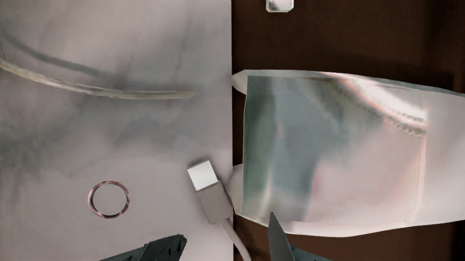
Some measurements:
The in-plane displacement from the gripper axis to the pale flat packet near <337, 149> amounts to 5 cm to the right and 2 cm up.
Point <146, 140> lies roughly 9 cm from the fingertips.
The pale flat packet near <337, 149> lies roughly 6 cm from the fingertips.
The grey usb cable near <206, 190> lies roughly 7 cm from the fingertips.
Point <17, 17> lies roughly 14 cm from the fingertips.
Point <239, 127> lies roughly 10 cm from the fingertips.
